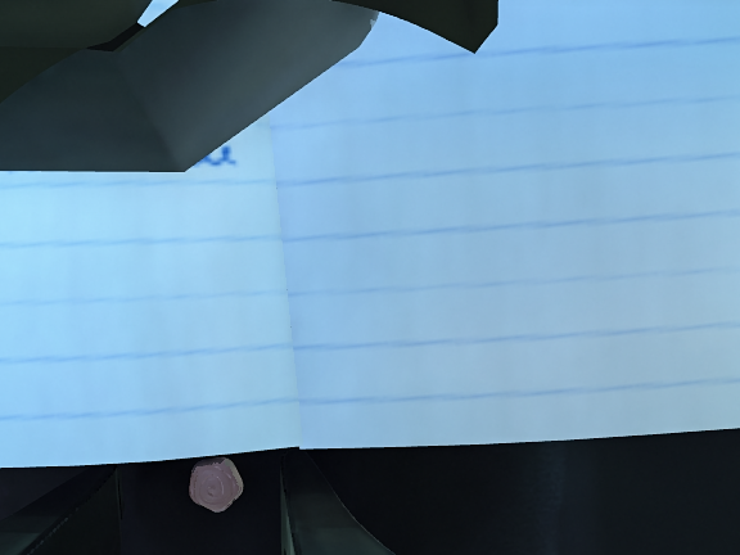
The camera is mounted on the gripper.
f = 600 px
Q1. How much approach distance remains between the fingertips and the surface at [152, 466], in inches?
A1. 0.3 inches

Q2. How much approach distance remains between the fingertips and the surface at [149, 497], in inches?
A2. 0.2 inches

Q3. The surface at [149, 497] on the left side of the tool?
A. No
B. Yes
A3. B. Yes

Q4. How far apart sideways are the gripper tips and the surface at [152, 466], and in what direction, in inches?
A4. Left 0.4 inches

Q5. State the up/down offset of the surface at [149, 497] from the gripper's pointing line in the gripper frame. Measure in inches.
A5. Down 0.3 inches

